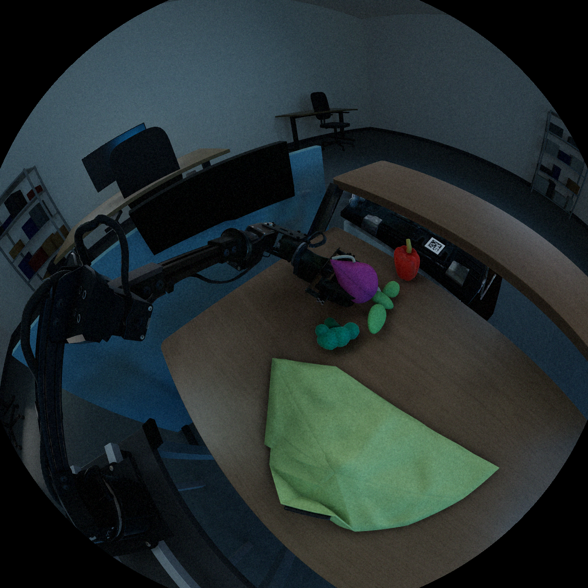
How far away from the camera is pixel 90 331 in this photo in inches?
3.45

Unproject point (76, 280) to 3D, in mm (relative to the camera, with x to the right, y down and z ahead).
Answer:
(-149, -9, 98)

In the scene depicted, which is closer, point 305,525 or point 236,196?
point 305,525

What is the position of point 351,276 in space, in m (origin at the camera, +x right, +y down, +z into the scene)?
(0.073, -0.022, 0.271)

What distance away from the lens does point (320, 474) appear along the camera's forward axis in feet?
0.563

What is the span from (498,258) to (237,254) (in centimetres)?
36.8

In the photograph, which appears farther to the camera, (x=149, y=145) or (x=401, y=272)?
(x=149, y=145)

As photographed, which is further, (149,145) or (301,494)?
(149,145)

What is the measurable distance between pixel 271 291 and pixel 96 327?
296 millimetres

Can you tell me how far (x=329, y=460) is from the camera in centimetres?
17.5

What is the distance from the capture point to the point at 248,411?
0.251m

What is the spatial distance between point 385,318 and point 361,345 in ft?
0.164

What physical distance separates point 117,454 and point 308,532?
1.008 ft

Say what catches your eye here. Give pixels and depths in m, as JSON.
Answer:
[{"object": "green broccoli toy", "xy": [331, 339], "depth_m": 0.266}, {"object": "red bell pepper toy", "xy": [406, 260], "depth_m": 0.310}, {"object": "purple plush turnip", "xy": [352, 280], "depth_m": 0.272}, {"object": "yellow green cloth", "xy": [340, 425], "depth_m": 0.205}]

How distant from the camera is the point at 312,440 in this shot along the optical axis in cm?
19.8

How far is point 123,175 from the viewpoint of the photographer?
3.369 feet

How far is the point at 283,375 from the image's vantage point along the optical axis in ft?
0.883

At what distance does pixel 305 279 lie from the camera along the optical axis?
13.45 inches
